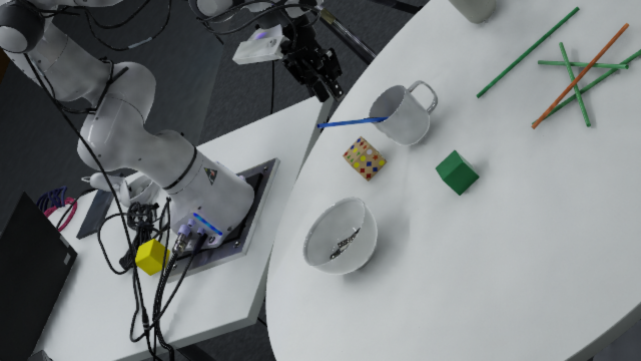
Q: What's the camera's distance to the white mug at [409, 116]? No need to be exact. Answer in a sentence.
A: Along the camera's viewing axis, the white mug at [409, 116] is 10 feet out.
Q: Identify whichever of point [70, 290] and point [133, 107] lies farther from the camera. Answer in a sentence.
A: Of the pair point [70, 290] and point [133, 107], the one farther out is point [70, 290].
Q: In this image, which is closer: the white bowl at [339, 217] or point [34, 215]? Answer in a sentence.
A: Of the white bowl at [339, 217] and point [34, 215], the camera is closer to the white bowl at [339, 217].
